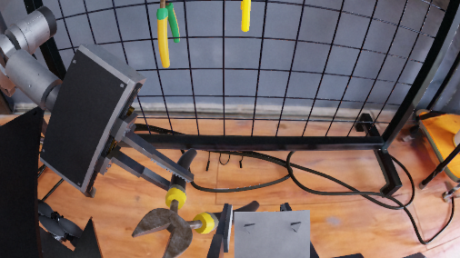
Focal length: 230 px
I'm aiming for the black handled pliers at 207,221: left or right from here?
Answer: left
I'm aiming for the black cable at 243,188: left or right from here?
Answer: left
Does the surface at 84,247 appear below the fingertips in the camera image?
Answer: yes
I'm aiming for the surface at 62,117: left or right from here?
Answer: left
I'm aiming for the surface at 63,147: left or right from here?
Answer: left
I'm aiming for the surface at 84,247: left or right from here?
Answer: left
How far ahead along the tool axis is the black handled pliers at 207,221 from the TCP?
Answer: 0.025 m
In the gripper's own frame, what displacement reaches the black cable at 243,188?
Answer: 0.015 m left, 0.132 m down and 0.381 m forward
